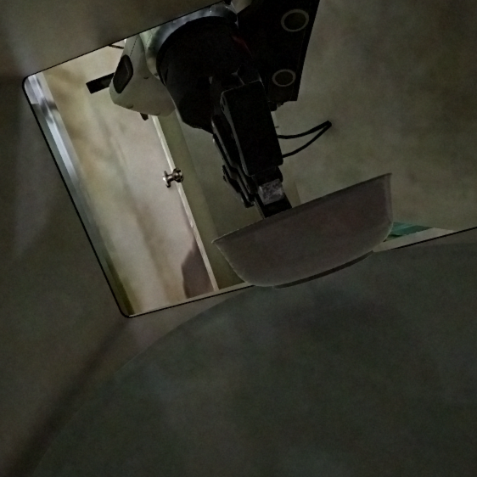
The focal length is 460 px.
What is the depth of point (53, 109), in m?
0.921
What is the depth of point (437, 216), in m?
0.479
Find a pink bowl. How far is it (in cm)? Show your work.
Location: (300, 237)
Endpoints: (234, 270), (392, 209)
Apparent size = sqrt((392 - 234)**2 + (270 - 209)**2) = 169 px
Physical size ~ 9.5 cm
Depth = focal length * physical size / apparent size = 460 * 9.5 / 169 = 25.9 cm
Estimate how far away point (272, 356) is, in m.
0.259
